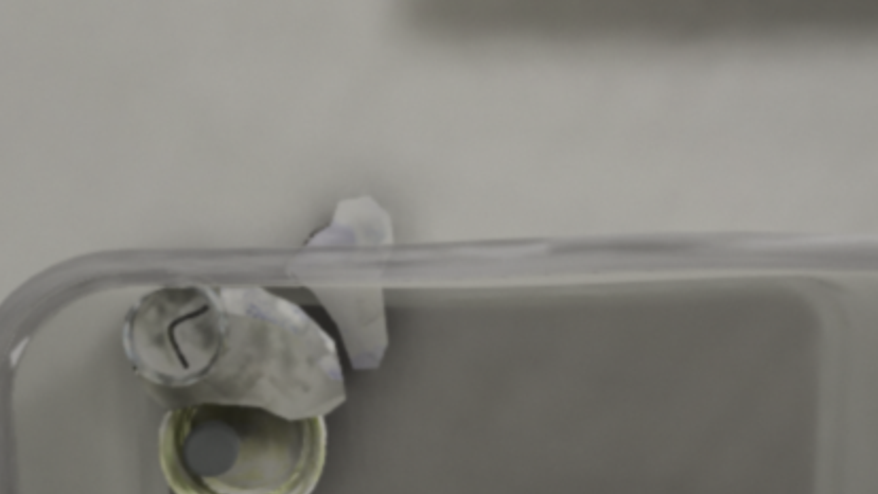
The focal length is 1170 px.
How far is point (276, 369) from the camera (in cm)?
22.2
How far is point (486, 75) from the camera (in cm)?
22.5
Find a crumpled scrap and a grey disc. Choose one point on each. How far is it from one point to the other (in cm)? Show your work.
Crumpled scrap: at (293, 359), depth ≈ 22.1 cm
Grey disc: at (217, 446), depth ≈ 22.4 cm
Offset in the image plane ≈ 2.2 cm
Depth offset = 22.4 − 22.1 = 0.3 cm
Straight-line distance = √(offset in the image plane² + depth offset²) = √(2.2² + 0.3²) = 2.2 cm
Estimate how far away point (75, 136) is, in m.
0.224
